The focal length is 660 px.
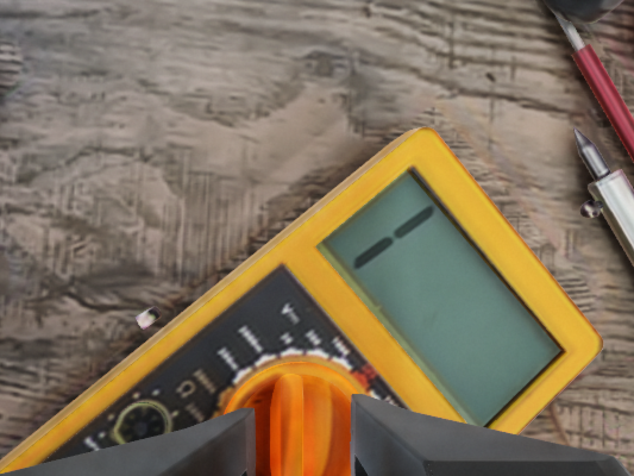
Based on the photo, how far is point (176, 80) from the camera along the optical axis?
16.2 centimetres

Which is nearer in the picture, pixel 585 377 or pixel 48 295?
pixel 48 295

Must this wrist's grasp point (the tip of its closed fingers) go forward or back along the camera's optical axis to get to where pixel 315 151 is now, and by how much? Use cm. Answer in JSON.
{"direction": "forward", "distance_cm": 3.4}

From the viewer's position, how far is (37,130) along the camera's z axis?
15.5cm

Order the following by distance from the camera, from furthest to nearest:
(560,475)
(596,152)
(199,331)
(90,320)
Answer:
(596,152)
(90,320)
(199,331)
(560,475)

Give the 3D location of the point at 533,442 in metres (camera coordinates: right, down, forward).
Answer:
(0.023, 0.022, 0.069)

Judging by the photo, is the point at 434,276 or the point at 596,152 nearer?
the point at 434,276

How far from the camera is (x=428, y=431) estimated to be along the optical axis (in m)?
0.077

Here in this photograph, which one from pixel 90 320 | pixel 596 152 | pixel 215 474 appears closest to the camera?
pixel 215 474

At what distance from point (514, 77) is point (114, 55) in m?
0.106

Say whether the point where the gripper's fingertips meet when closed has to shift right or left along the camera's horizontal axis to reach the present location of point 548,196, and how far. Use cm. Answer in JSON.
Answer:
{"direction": "right", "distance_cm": 6.7}

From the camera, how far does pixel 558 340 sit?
154 mm

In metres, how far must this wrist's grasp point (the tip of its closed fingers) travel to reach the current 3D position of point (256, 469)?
0.015

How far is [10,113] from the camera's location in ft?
0.505

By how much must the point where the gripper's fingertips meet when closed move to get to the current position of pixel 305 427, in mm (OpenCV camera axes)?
(0, 2, 8)

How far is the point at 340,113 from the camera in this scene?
0.558 ft

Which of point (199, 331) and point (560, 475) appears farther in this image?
point (199, 331)

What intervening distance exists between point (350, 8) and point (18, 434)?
13.2 centimetres

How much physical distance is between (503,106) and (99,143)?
0.350 feet

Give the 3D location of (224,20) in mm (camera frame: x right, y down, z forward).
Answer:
(-23, -55, 165)

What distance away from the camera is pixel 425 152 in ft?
0.483

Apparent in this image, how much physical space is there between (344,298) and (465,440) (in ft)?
0.240

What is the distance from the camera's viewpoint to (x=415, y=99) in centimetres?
17.5

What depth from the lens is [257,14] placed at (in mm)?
167

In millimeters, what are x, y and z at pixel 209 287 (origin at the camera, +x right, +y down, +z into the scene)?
(-26, 12, 161)
